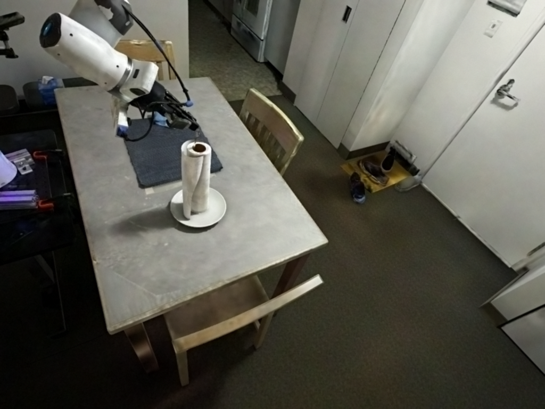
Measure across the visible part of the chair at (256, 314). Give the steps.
True size ~ 34.2 cm
Edges: (174, 349), (302, 295)
Size in the image = sqrt((302 - 174)**2 + (349 - 295)**2) = 139 px
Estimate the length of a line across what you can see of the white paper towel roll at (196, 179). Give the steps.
True size ~ 8.6 cm
Edges: (182, 179), (209, 179)
Size in the image = 209 - 182 = 27 px
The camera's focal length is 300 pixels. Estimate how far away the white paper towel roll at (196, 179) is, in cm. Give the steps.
Distance = focal length * true size / size in the image = 300 * 8.6 / 27 = 95.6 cm
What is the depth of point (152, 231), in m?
1.02
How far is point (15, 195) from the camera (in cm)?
97.4
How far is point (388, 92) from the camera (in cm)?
228.6
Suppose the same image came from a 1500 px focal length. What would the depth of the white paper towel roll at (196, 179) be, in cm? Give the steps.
Distance = focal length * true size / size in the image = 1500 * 8.6 / 27 = 477.8 cm
